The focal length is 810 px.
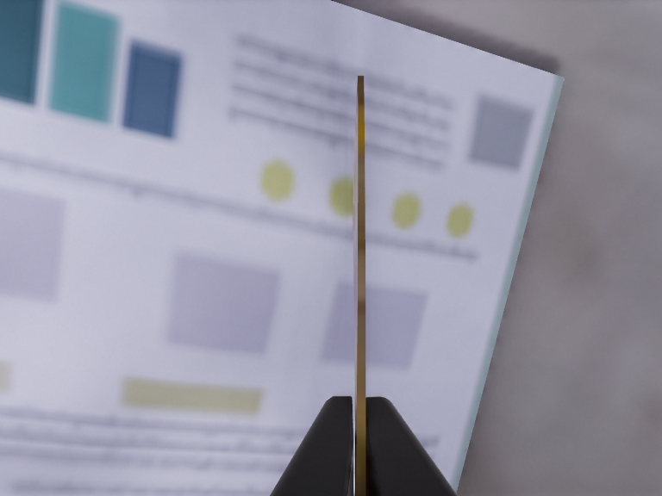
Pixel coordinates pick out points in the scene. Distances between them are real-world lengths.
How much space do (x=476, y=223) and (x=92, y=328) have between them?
0.085m

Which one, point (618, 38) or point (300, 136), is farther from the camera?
point (618, 38)

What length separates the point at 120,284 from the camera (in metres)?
0.159

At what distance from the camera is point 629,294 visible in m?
0.206

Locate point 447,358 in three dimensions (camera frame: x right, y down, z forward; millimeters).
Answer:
(27, 26, 187)

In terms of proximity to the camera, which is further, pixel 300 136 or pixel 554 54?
pixel 554 54

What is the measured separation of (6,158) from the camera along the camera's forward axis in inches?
5.81

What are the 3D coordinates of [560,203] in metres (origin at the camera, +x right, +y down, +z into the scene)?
(0.055, -0.011, 0.194)

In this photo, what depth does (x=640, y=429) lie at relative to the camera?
0.708 ft

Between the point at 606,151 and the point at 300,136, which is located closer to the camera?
the point at 300,136

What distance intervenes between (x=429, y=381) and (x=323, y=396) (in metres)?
0.026

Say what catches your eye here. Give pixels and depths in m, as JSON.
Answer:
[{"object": "thin rectangular panel", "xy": [358, 231], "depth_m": 0.118}]

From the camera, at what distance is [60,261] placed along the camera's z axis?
154 millimetres

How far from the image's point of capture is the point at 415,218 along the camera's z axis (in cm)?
17.8

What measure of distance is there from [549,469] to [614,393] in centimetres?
2.6

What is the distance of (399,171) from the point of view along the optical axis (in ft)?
0.572

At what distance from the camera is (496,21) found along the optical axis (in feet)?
0.589

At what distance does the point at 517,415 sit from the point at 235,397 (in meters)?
0.074
